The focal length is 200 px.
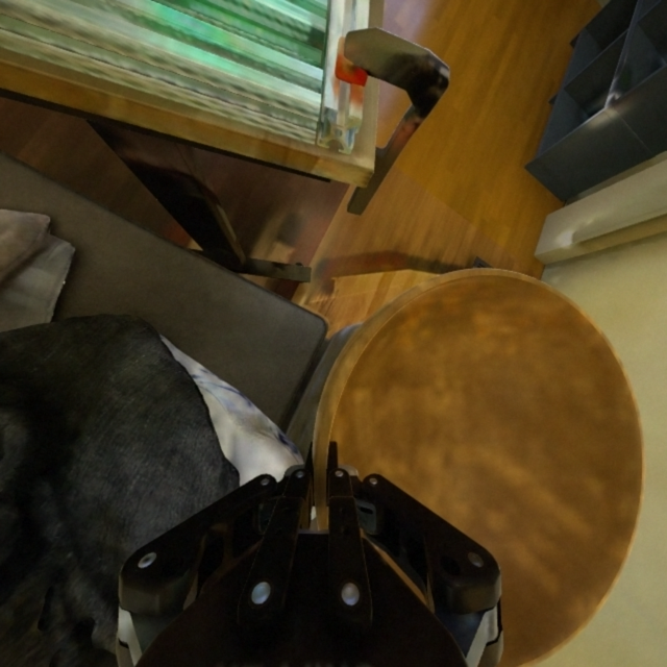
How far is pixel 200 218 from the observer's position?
44.0cm

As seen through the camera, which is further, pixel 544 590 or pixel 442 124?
pixel 442 124

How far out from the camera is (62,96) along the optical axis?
182 mm

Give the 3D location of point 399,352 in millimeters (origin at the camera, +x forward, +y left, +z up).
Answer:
(248, -81, -24)

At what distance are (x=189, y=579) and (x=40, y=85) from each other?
377 millimetres

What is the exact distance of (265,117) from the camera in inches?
7.72

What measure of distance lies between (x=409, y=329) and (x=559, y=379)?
15.8 cm

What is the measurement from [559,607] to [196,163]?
2.157ft

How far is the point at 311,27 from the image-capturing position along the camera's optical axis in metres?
0.185

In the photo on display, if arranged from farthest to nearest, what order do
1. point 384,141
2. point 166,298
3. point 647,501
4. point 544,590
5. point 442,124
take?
point 442,124 → point 384,141 → point 647,501 → point 166,298 → point 544,590

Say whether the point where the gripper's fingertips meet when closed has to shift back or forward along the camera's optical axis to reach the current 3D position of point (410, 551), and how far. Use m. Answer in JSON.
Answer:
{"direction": "back", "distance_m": 0.070}

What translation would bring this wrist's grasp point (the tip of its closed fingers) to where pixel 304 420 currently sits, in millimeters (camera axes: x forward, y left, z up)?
(184, 41, -53)

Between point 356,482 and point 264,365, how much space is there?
0.390m

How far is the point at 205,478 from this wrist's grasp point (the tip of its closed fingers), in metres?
0.147

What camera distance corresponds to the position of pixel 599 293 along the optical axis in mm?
1038

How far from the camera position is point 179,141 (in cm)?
25.7

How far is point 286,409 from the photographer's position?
19.06 inches

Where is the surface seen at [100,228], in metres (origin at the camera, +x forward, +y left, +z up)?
(0.398, 0.460, 0.207)

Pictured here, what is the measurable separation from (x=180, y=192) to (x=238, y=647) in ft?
1.704

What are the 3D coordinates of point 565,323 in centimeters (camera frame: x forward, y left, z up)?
(17.9, -20.6, 0.9)

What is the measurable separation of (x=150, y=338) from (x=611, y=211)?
198.9 cm

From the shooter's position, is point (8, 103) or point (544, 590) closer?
point (544, 590)

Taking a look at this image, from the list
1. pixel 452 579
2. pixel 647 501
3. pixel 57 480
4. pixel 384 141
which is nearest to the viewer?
pixel 452 579

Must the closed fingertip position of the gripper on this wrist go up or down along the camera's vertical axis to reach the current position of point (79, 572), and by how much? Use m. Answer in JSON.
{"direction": "down", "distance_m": 0.122}

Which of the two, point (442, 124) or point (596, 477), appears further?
point (442, 124)

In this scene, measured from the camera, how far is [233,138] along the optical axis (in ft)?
0.681

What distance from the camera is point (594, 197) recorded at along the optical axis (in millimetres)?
1148
